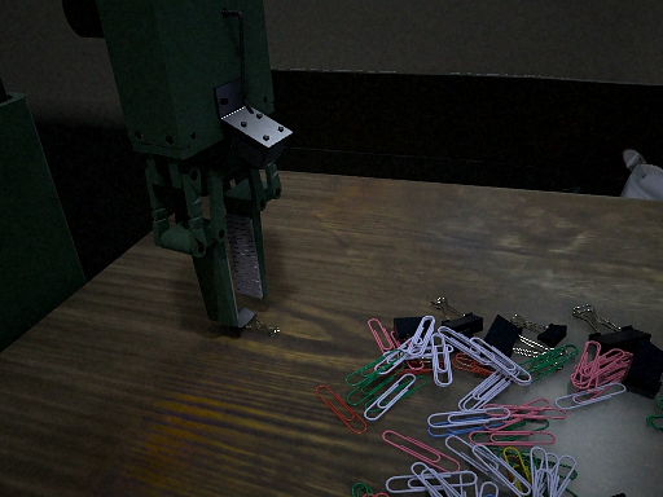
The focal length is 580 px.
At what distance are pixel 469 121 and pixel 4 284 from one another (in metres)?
0.75

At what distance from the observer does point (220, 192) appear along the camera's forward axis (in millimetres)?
359

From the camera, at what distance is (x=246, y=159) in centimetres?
34.4

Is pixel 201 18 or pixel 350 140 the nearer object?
pixel 201 18

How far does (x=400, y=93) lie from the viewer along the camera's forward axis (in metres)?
0.99

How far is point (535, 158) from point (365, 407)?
0.70 metres

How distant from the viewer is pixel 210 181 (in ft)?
1.15

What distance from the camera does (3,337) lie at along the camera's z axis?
1.429ft

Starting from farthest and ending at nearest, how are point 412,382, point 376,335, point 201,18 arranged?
point 376,335 → point 412,382 → point 201,18

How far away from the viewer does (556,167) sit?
3.044 feet

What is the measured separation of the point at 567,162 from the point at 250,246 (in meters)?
0.68

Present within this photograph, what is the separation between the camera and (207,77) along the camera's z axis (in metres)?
0.32

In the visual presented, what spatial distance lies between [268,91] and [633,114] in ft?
2.32

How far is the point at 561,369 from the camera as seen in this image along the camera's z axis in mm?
375

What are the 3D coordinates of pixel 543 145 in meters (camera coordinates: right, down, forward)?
(0.337, -0.164, 0.927)

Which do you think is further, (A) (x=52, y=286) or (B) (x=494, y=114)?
(B) (x=494, y=114)

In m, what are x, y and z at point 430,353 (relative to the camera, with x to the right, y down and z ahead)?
(0.065, 0.069, 0.381)

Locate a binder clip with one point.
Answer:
[242, 319]
